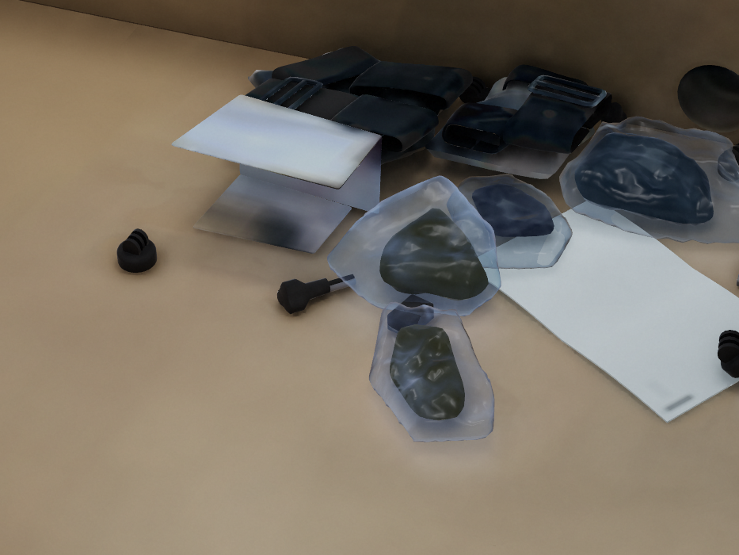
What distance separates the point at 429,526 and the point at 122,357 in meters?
0.245

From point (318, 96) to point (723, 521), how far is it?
441 mm

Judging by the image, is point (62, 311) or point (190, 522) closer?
point (190, 522)

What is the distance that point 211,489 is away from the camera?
57.87 inches

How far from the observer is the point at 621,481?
1464 mm

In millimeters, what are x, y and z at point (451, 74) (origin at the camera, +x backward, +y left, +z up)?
(-1729, -57, 139)

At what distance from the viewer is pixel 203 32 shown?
1.847 meters

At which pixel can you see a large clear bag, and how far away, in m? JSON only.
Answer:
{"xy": [655, 198], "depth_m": 1.628}

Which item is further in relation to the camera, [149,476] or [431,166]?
[431,166]

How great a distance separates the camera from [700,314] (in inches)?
61.96

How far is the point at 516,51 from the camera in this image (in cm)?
174.7

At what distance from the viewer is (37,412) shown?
5.014 ft

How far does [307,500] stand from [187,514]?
0.230 ft

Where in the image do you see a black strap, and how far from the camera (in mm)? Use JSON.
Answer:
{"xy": [509, 117], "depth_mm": 1676}

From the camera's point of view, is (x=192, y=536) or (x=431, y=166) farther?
(x=431, y=166)

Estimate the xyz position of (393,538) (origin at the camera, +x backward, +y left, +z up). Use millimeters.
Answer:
(-1433, -14, -149)

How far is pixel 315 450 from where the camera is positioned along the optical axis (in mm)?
1493

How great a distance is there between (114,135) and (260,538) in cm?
42.0

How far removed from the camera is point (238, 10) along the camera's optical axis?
5.977 ft
